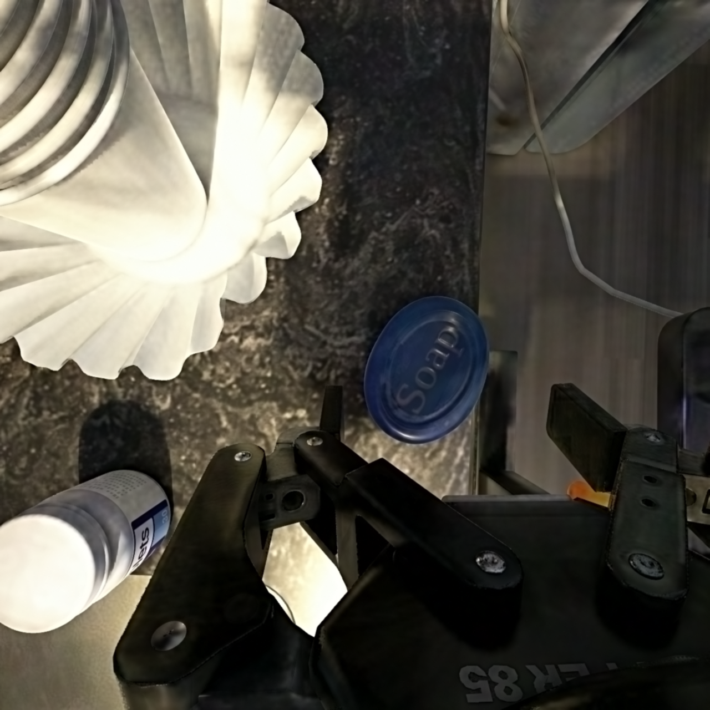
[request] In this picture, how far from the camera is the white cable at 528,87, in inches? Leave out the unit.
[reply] 21.0
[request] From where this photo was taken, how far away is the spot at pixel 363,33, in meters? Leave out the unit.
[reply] 0.232
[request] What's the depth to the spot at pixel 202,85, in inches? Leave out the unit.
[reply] 8.6
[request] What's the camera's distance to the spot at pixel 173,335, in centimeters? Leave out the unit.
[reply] 19.0
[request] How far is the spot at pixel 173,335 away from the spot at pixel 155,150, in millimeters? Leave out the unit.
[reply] 76
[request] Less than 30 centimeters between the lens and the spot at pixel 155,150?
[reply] Yes.
